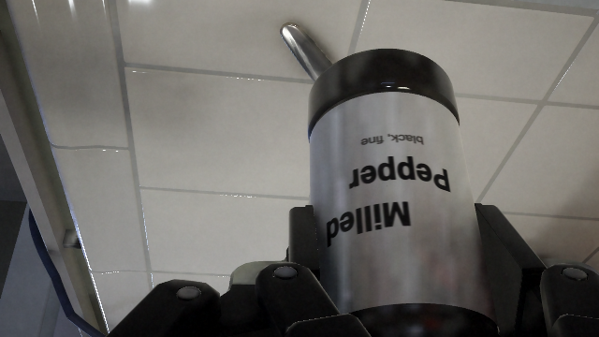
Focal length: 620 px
Find the real distance, not the image one, between the utensil @ (313, 52) and the point at (583, 94).
1: 1.459 m 2: 0.145 m 3: 0.312 m 4: 0.675 m
-> 2
How far from the camera would you say the utensil @ (313, 52) is?
1: 0.291 m 2: 0.061 m 3: 0.133 m 4: 0.633 m
-> 1
Find the distance between the point at (389, 73) and the camera.
1: 0.169 m 2: 0.328 m
-> 1
how far apart the point at (507, 231) and the point at (94, 2)
1: 0.445 m 2: 0.207 m
-> 2
Need the closer of the point at (15, 331) and the point at (186, 144) to the camera.
1: the point at (15, 331) 2: the point at (186, 144)
-> 2
Could you figure out which of the point at (507, 231) and the point at (583, 94) is farther away?
1: the point at (583, 94) 2: the point at (507, 231)
-> 1
Can you tell me whether the point at (94, 2) or the point at (392, 95) is closer to the camera?
1: the point at (94, 2) 2: the point at (392, 95)
-> 2
